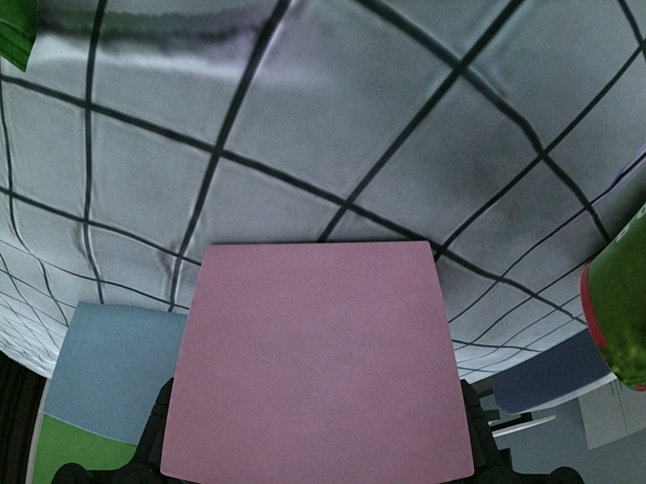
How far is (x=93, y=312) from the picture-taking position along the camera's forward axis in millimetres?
131

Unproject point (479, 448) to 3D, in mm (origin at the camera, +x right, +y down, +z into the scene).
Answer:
(38, 51, 58)

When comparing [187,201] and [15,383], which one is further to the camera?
[15,383]

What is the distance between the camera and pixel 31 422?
0.426m

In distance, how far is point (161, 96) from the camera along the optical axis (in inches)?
2.34

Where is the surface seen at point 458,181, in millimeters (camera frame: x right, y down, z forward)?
(38, -17, 81)

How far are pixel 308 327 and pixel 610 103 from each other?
0.347 ft

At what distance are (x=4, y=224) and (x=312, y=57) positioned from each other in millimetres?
136

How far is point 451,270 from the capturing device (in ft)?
0.344

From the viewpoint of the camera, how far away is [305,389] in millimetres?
64

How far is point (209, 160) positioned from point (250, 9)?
0.040 metres

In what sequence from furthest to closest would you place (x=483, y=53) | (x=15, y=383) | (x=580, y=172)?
(x=15, y=383) → (x=580, y=172) → (x=483, y=53)

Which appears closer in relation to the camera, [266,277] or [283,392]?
[283,392]

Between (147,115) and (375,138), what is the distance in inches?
2.21

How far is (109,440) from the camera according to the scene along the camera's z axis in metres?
0.094

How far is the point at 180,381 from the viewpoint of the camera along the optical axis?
6.4 centimetres

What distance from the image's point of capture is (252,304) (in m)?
0.079
